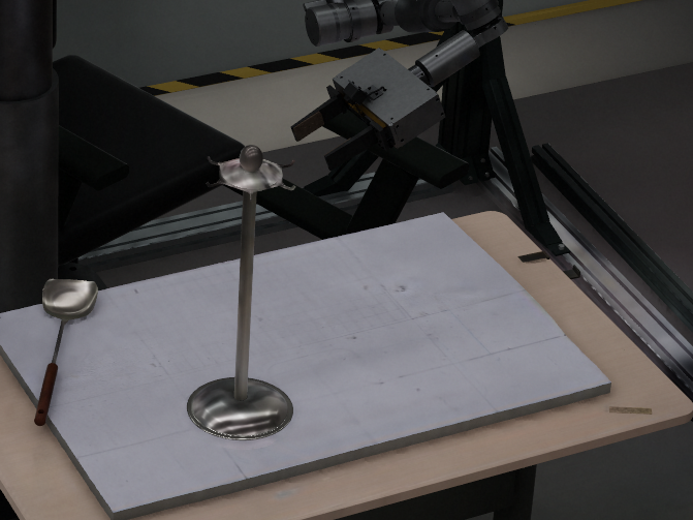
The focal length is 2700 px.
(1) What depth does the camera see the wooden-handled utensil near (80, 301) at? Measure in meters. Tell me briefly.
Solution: Close to 4.05 meters.
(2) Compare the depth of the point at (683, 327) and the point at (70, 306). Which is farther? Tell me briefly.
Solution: the point at (683, 327)
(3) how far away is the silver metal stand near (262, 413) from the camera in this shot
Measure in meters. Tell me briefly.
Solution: Close to 3.83 meters.
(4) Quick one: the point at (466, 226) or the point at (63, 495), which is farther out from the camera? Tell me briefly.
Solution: The point at (466, 226) is farther.
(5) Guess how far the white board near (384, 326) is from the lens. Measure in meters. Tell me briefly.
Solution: That's 4.06 meters.
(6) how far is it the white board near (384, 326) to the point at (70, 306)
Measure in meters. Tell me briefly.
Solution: Best guess: 0.47 meters.
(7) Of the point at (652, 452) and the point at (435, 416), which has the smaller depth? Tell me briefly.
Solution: I'd say the point at (435, 416).
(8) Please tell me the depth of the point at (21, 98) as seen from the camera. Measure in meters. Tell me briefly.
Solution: Roughly 4.20 meters from the viewpoint.
